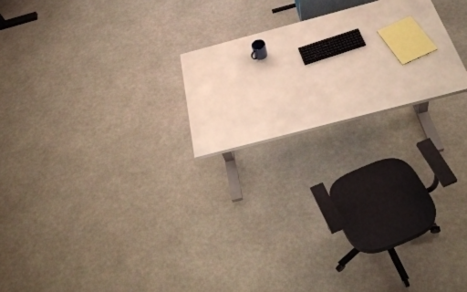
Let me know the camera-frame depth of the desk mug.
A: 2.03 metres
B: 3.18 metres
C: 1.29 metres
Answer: B: 3.18 metres
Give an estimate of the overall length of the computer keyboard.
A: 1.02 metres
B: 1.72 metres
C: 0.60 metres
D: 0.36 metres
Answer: D: 0.36 metres
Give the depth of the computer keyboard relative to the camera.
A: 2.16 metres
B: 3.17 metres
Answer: B: 3.17 metres
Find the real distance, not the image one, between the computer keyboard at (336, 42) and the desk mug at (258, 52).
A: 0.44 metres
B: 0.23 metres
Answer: A: 0.44 metres
